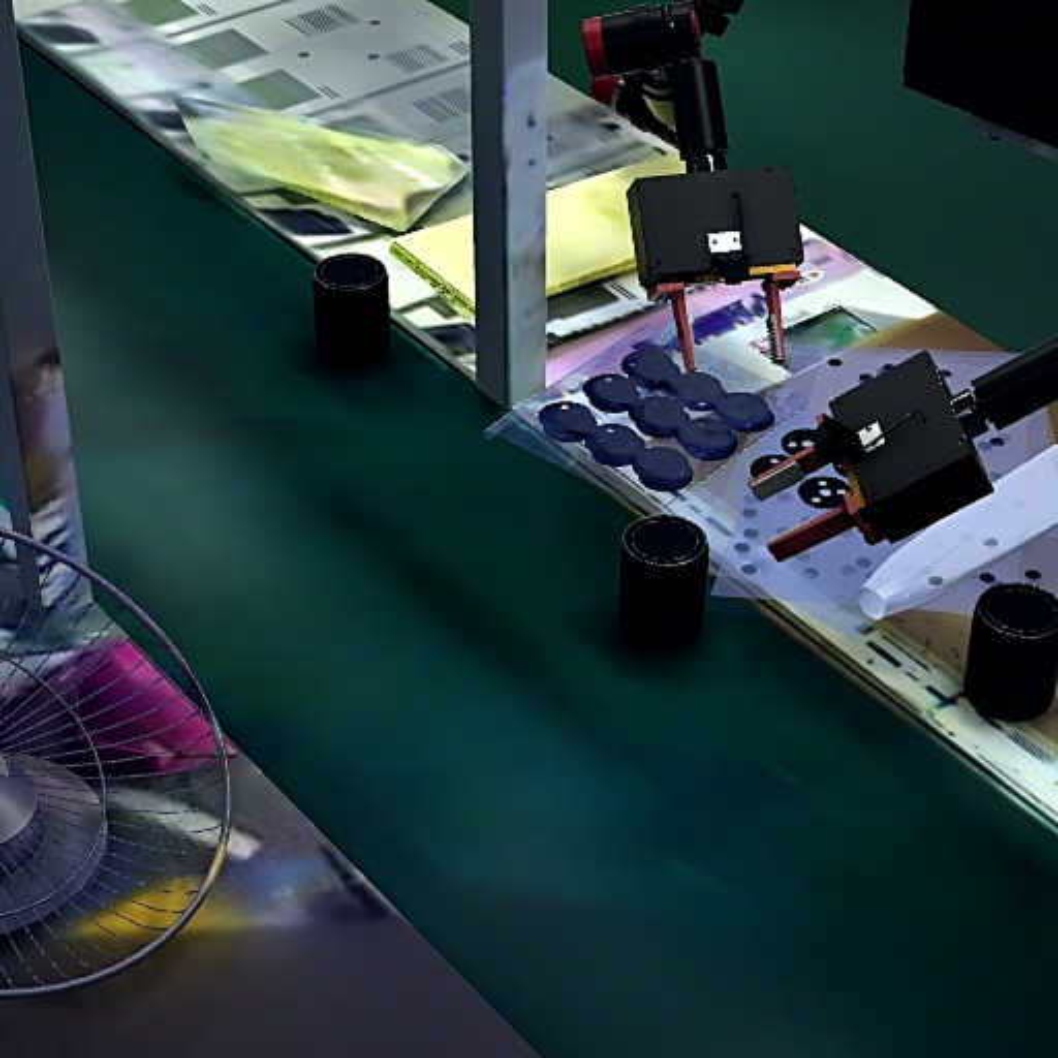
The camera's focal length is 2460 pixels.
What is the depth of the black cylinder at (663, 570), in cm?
194.2
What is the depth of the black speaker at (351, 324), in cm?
226.7
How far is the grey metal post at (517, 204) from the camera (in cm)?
209.4
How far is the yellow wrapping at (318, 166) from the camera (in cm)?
250.8
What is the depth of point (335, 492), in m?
2.108
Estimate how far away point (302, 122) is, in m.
2.597
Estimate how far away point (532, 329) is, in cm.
216.4
